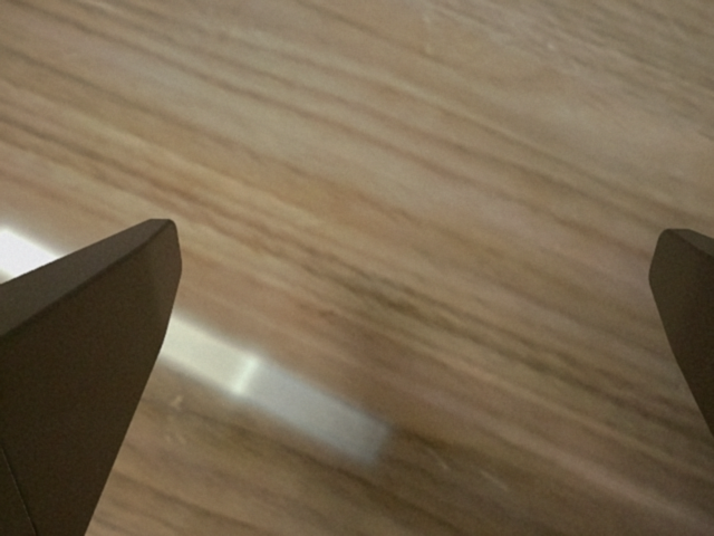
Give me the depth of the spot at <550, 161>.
166 mm

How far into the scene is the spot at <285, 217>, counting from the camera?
166 mm

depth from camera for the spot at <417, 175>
166 mm

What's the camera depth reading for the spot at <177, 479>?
161 mm

